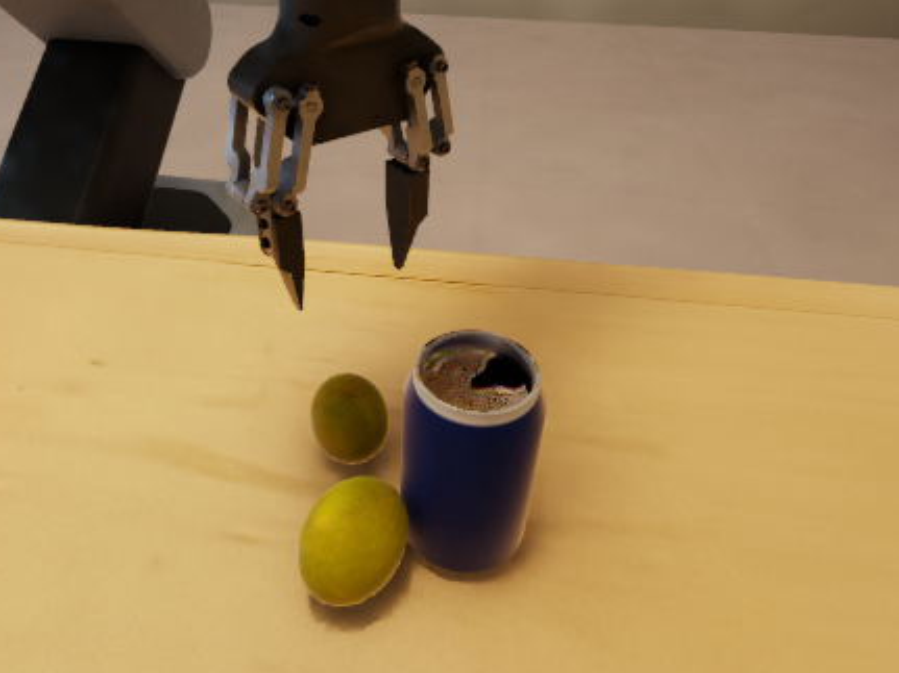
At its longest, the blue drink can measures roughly 5 in.
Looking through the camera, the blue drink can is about 13 in away.
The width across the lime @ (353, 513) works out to 2 in.
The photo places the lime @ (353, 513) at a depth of 12 in.
